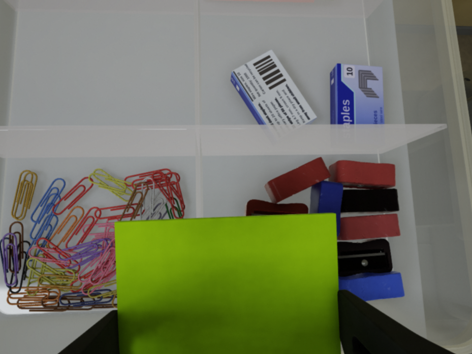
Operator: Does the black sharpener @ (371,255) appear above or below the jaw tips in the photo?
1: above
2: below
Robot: 1: above
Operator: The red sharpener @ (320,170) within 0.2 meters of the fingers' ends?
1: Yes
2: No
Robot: 1: Yes
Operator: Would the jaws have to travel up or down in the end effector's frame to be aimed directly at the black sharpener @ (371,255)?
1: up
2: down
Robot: 2: down
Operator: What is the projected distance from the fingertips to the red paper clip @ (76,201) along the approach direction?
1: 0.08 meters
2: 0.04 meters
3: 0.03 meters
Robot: 1: 0.08 meters
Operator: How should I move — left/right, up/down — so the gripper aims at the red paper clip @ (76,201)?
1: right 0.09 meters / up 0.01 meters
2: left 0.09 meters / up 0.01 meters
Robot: 2: left 0.09 meters / up 0.01 meters
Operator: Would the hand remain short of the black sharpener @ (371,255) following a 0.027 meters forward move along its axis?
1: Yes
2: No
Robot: 1: Yes
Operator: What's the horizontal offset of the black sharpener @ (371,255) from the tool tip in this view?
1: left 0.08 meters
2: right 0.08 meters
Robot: 2: right 0.08 meters
